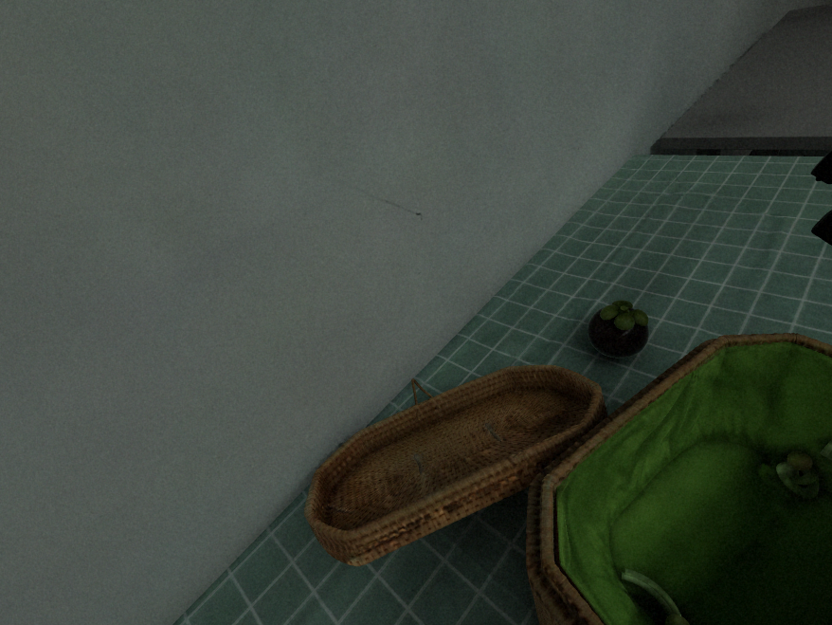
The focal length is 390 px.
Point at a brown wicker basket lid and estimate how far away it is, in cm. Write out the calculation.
Position in the image: (438, 462)
Endpoints: (304, 511), (586, 378)
Size in pixels = √((586 − 304)² + (511 − 378)²) = 312 px
True size ≈ 27.7 cm
Depth = focal length × true size / size in pixels = 390 × 27.7 / 312 = 34.6 cm
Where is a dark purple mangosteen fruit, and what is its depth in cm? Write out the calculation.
Position in the image: (612, 339)
Endpoints: (602, 354), (633, 309)
Size in pixels = √((633 − 602)² + (354 − 309)²) = 55 px
True size ≈ 6.0 cm
Depth = focal length × true size / size in pixels = 390 × 6.0 / 55 = 42.5 cm
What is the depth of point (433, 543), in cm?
35.8
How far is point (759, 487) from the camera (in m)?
0.299
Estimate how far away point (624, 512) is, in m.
0.310
